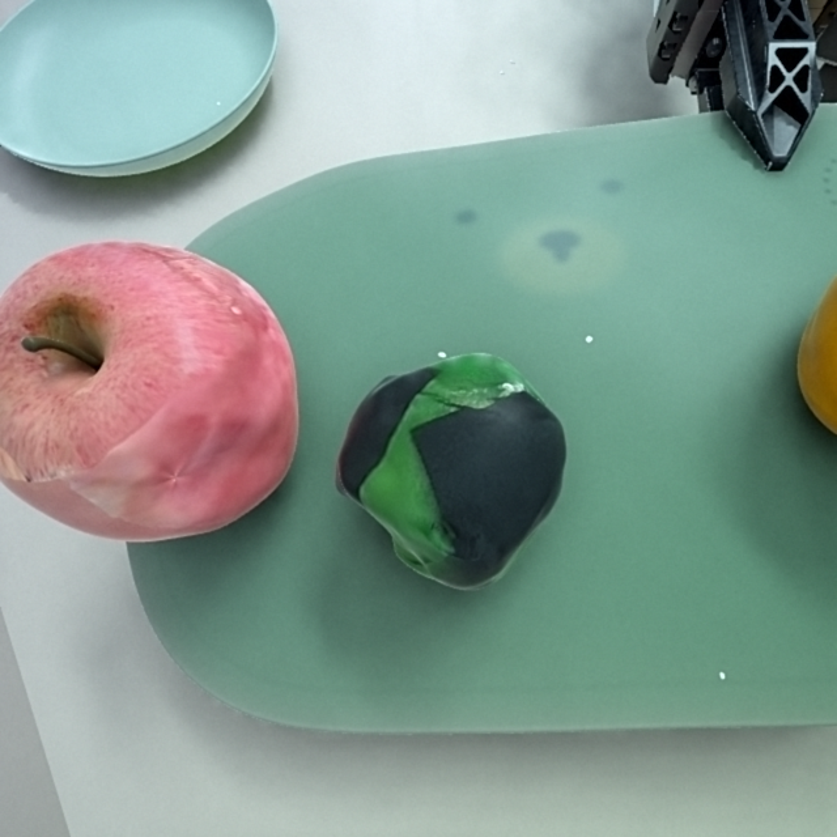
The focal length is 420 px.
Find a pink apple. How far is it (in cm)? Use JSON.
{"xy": [149, 335], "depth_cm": 8.5}
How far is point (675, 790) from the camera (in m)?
0.15
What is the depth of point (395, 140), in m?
0.26
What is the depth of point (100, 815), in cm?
15.9
